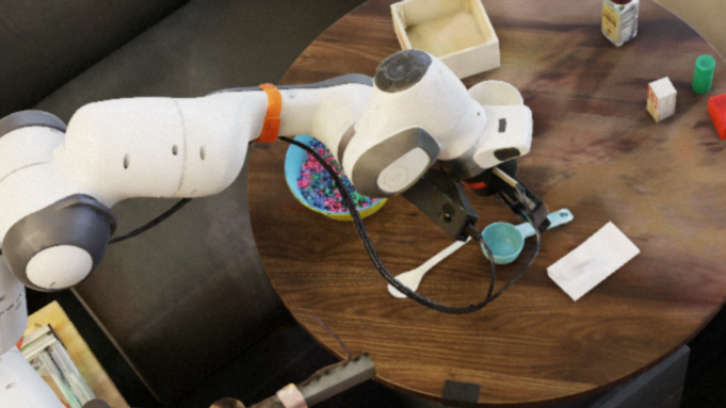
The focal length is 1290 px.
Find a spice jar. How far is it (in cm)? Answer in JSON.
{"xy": [614, 23], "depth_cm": 196.1}
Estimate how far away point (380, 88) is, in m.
1.493
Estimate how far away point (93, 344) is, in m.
3.022
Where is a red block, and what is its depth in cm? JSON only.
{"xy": [724, 116], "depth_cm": 189.6}
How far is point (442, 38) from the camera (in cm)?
202.3
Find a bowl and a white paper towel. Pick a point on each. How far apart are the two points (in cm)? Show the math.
Bowl: pixel (290, 164), depth ≈ 187.1 cm
White paper towel: pixel (616, 247), depth ≈ 183.9 cm
Difference across the image ≈ 48.4 cm
Depth difference = 187.1 - 183.9 = 3.2 cm
Total distance = sqrt(difference across the image^2 + depth difference^2) = sqrt(48.4^2 + 3.2^2) = 48.5 cm
